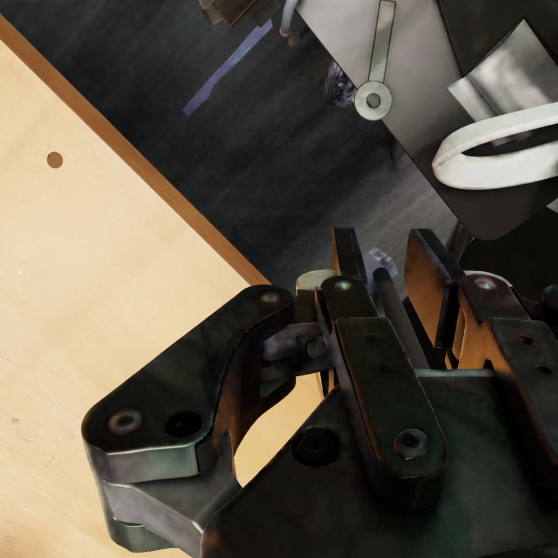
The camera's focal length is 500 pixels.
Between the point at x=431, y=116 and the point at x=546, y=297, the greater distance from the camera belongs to the point at x=431, y=116.
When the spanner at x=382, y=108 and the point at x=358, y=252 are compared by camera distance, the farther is the spanner at x=382, y=108.
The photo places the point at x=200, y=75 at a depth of 41 inches.
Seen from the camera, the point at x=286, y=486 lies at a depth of 3 inches.
